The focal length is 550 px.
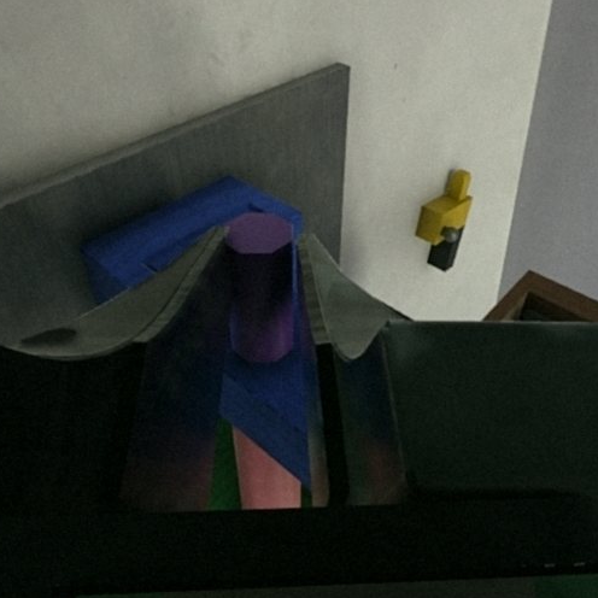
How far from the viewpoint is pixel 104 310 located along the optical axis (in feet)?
0.288

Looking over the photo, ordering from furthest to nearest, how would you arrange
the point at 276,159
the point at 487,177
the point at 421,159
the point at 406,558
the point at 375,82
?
1. the point at 487,177
2. the point at 421,159
3. the point at 375,82
4. the point at 276,159
5. the point at 406,558

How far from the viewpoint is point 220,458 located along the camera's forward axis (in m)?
0.256

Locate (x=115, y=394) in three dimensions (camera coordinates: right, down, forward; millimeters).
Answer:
(-22, 11, 67)

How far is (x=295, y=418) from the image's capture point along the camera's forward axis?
0.151m

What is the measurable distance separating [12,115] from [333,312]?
108 mm

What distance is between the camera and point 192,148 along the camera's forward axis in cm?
18.0

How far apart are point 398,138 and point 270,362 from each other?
175mm

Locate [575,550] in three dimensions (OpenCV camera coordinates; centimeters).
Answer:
(1.4, 1.2, 2.8)

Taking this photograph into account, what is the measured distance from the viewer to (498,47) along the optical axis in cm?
33.0

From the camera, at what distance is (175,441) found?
0.294 ft

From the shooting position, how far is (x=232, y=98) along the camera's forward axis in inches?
7.60

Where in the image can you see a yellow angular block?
[438,218]

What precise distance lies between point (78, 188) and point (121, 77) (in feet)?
0.114

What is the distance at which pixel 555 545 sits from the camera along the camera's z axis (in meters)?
0.028

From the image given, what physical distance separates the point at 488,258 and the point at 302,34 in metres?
0.369

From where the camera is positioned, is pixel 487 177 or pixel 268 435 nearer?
pixel 268 435

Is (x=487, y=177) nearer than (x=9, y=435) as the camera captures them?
No
